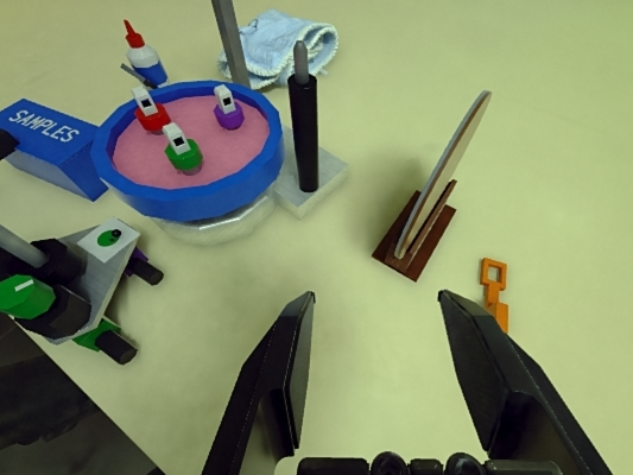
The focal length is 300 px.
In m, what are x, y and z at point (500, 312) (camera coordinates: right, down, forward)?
(0.155, 0.063, 0.236)

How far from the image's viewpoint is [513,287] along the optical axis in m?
0.273

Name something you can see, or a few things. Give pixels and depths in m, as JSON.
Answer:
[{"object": "box", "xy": [10, 131], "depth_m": 0.324}, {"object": "triangular plate assembly", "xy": [86, 293], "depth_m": 0.241}, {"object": "disc", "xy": [431, 184], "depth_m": 0.179}, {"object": "link", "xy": [494, 287], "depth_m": 0.266}]

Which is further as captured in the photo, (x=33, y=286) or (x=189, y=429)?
(x=189, y=429)

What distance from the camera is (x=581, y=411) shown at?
21.7 centimetres

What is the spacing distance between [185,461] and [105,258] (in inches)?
6.49

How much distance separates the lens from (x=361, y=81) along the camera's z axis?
0.463 m

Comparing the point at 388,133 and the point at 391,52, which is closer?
the point at 388,133

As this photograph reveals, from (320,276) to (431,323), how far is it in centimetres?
11.0

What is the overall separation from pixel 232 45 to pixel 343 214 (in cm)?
20.6

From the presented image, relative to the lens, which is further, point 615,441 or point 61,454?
point 61,454

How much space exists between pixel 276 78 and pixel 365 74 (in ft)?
0.487

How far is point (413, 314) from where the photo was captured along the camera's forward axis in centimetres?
26.3

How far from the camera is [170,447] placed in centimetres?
22.0

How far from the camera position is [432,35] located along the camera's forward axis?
0.544 meters

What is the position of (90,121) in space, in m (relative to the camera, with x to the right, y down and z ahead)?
(-0.290, -0.151, 0.415)

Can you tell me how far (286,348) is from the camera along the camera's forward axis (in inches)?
3.17

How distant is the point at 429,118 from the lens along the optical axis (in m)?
0.413
